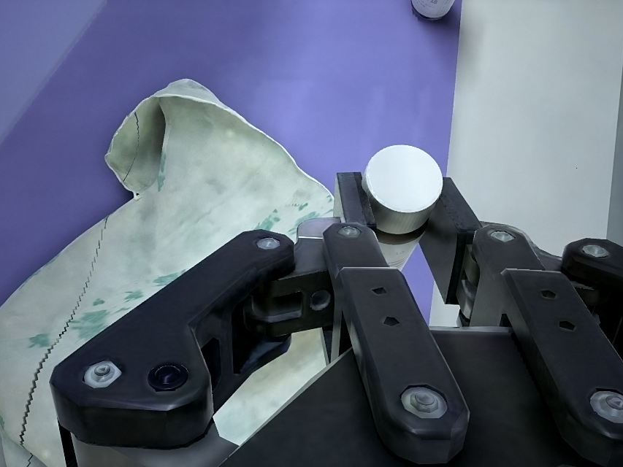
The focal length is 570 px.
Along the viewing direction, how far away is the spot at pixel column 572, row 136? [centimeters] 33.3
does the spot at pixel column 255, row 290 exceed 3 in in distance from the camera Yes
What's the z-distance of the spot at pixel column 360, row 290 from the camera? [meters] 0.099
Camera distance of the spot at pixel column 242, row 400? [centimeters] 26.2
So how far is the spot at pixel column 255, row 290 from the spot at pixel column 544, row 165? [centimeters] 25.5
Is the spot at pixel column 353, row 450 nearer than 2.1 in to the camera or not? No
